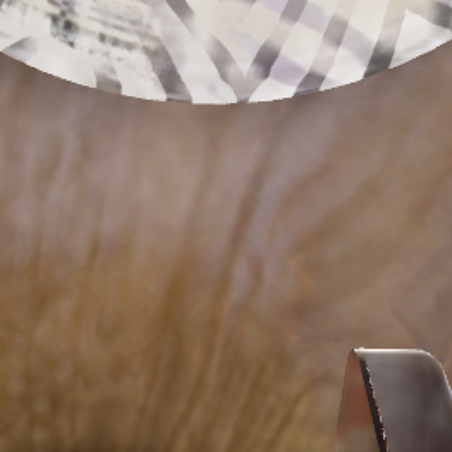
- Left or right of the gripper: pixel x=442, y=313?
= right
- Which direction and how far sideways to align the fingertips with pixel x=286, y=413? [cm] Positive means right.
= +4.2
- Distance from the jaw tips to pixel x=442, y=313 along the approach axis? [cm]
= 13.8
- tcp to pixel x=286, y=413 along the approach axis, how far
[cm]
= 13.6
